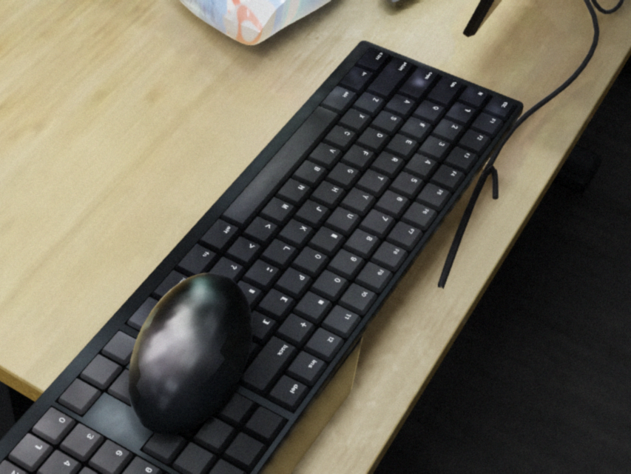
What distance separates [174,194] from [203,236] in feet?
0.371

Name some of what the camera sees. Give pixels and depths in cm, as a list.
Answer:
- mouse (181,358): 62.1 cm

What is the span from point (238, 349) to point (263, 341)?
35 millimetres

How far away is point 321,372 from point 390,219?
0.120 meters

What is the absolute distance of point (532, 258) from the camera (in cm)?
179.3

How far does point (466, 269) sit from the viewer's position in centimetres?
80.9

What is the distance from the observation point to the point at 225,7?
2.927 feet

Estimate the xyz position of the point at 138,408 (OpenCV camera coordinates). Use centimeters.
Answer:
(-9.2, 9.0, 62.3)

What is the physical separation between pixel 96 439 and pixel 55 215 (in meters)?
0.224

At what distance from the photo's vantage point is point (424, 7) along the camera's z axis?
0.973m

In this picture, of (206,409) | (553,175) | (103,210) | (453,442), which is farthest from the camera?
(453,442)

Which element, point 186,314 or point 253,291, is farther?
point 253,291

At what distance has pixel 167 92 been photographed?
887mm

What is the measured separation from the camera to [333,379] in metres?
0.676

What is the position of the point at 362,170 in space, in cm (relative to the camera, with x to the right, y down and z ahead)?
(3.0, -4.2, 76.4)

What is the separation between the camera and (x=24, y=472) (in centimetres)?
61.5

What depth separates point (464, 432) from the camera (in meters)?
1.597

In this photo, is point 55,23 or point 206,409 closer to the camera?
point 206,409
